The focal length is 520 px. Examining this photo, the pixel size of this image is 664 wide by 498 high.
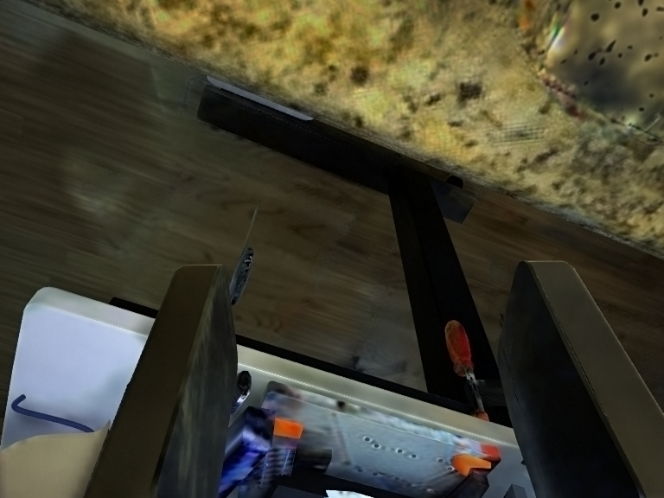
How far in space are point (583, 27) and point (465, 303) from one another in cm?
56.1

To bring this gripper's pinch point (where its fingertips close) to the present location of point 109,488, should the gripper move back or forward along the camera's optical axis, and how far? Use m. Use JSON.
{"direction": "back", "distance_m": 0.037}

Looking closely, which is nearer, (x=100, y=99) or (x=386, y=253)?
(x=100, y=99)

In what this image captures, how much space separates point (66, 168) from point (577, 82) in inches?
50.45

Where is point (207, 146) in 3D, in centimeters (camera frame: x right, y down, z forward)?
(-29.8, -24.4, 124.1)

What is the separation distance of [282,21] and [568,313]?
225 mm

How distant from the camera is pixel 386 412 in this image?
48.2 centimetres

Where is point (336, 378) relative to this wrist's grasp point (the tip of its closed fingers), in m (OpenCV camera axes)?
(-0.001, 0.111, 0.404)

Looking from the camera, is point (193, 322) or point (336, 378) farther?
point (336, 378)

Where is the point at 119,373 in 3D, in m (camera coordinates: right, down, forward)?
(-0.187, 0.110, 0.458)

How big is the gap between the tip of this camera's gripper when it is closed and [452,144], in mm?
219

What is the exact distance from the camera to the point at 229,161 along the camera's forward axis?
4.136ft

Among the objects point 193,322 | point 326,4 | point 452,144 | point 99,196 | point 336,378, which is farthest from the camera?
point 99,196

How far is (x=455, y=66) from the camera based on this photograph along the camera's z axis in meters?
0.26

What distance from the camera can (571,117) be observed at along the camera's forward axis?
0.892ft

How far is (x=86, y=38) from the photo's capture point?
1.11 meters

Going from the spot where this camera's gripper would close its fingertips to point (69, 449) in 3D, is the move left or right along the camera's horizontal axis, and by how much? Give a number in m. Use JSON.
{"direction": "left", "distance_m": 0.031}

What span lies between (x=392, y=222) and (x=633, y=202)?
105.0cm

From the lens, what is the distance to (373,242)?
1381mm

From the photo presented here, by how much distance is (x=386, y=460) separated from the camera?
0.49 metres

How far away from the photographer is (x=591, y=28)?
9.78 inches

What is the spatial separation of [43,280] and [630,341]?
1.72 metres

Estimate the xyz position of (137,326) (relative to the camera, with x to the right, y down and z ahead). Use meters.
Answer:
(-0.164, 0.065, 0.439)

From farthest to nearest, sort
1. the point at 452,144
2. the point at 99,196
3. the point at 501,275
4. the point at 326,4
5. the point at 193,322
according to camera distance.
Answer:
the point at 501,275 > the point at 99,196 > the point at 452,144 > the point at 326,4 > the point at 193,322

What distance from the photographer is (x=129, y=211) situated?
133.9 cm

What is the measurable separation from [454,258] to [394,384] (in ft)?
1.27

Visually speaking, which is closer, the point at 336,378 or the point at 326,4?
the point at 326,4
